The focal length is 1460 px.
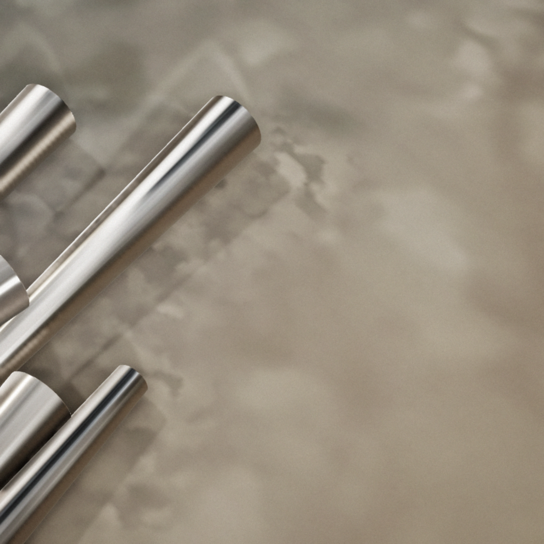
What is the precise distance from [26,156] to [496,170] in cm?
14.6

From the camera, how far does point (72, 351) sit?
0.419 m

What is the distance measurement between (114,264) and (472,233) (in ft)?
0.358

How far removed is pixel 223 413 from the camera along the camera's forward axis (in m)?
0.408

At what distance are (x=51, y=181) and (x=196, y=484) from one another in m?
0.115

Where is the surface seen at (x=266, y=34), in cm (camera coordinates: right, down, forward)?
(-0.2, -8.0, 49.5)

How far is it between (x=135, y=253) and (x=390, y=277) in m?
0.076

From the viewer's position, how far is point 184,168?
43.7cm

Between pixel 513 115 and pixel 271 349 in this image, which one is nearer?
pixel 271 349

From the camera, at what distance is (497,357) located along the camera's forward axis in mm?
419

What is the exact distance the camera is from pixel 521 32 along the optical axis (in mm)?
498

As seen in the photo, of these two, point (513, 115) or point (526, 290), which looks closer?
point (526, 290)

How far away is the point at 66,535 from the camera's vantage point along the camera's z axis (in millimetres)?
384

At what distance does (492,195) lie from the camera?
1.493ft

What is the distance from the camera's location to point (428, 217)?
0.449 m

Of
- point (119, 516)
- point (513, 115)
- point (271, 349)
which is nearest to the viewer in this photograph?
point (119, 516)

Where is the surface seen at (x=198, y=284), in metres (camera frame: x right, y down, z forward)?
(-0.022, 0.004, 0.433)
